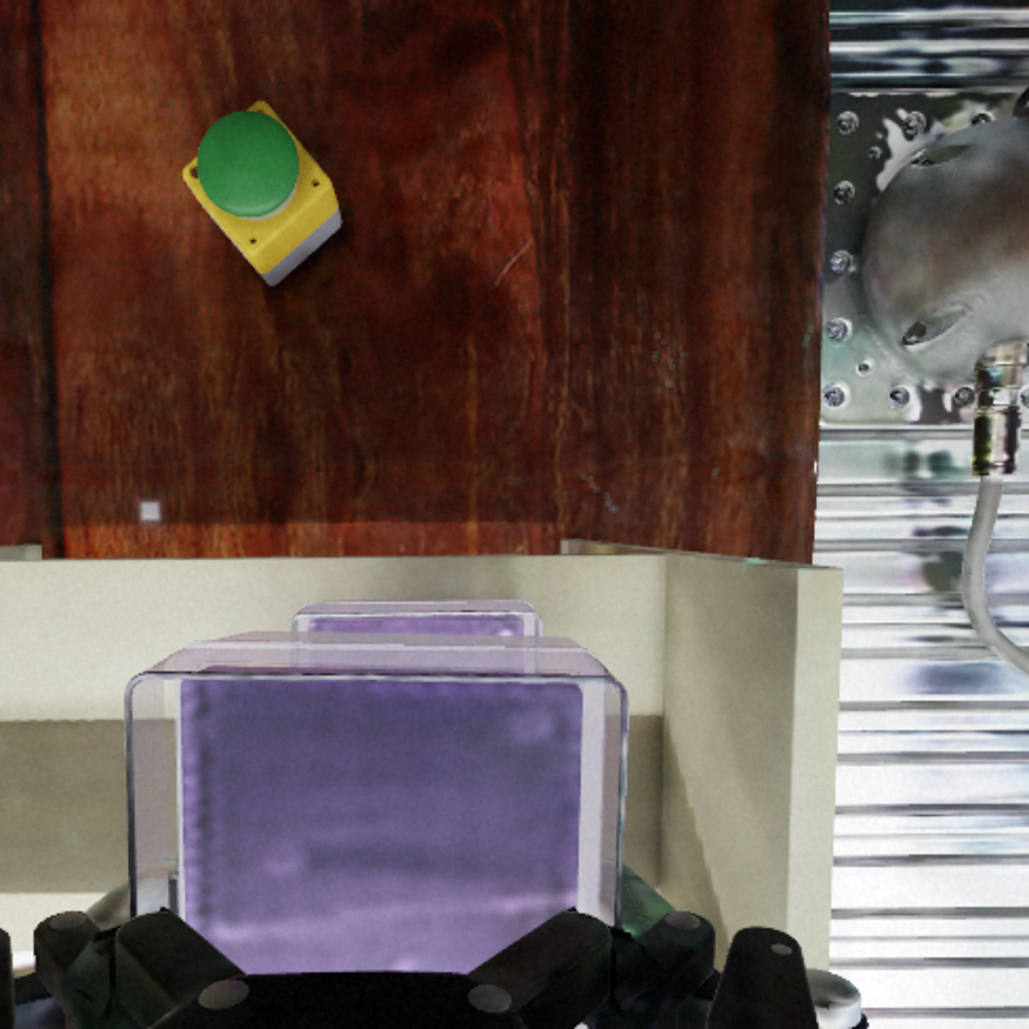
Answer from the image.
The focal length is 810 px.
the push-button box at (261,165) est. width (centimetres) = 7
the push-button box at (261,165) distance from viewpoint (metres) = 0.48
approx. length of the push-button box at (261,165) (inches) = 4
